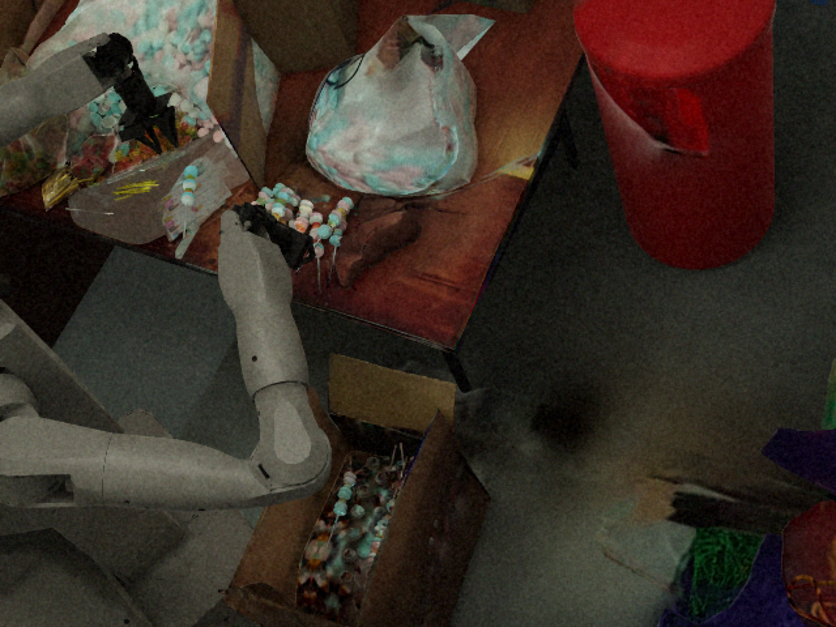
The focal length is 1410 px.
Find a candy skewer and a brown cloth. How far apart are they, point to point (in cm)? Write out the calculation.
Candy skewer: at (344, 205), depth: about 271.1 cm
Brown cloth: at (378, 226), depth: about 263.2 cm
Difference across the image: about 8.1 cm
Depth difference = 271.1 - 263.2 = 7.9 cm
Straight-line distance = sqrt(difference across the image^2 + depth difference^2) = sqrt(8.1^2 + 7.9^2) = 11.3 cm
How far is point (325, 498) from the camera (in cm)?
300.8
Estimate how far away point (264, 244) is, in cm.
237.2
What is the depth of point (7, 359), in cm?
224.5
